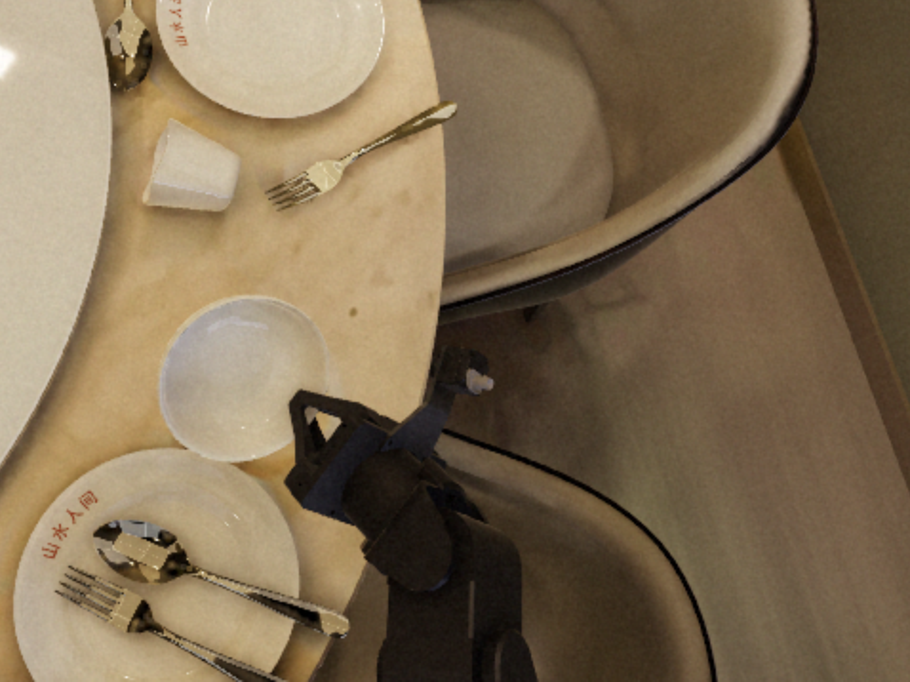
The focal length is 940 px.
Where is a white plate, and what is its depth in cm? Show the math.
Position in the image: (256, 40)
Opposite edges: (156, 18), (384, 18)
Size in the image = 384 - 156 = 228 px
Real size ≈ 20.3 cm
Depth = focal length * real size / size in the image = 940 * 20.3 / 228 = 83.7 cm
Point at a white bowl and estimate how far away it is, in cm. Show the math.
Position in the image: (265, 362)
Opposite edges: (190, 451), (291, 303)
Size in the image = sqrt((291 - 190)^2 + (451 - 303)^2) = 179 px
Real size ≈ 11.9 cm
Depth = focal length * real size / size in the image = 940 * 11.9 / 179 = 62.5 cm
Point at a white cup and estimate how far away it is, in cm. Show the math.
Position in the image: (202, 176)
Opposite edges: (184, 207), (204, 137)
Size in the image = sqrt((204 - 184)^2 + (207 - 137)^2) = 73 px
Real size ≈ 5.9 cm
Depth = focal length * real size / size in the image = 940 * 5.9 / 73 = 76.0 cm
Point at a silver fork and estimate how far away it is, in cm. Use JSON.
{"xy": [130, 604], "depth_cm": 69.7}
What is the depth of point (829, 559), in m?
1.633
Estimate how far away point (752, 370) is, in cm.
170.9
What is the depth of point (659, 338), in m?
1.693
